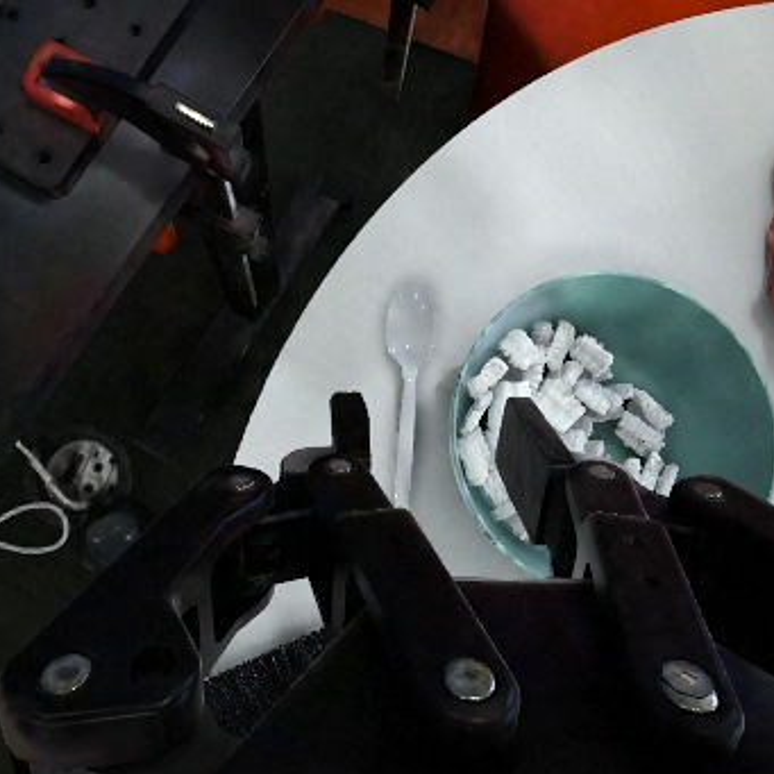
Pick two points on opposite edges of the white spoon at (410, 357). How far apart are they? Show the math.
Real size ≈ 12.6 cm
Endpoints: (410, 279), (410, 489)
Size in the image = 489 − 279 = 210 px
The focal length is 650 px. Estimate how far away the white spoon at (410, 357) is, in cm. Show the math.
Distance = focal length × real size ÷ size in the image = 650 × 12.6 ÷ 210 = 39.0 cm
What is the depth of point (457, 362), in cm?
39.8
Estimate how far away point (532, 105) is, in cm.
42.2
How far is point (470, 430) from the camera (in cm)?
35.3
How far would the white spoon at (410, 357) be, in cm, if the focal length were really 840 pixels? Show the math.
Distance = focal length × real size ÷ size in the image = 840 × 12.6 ÷ 210 = 50.4 cm
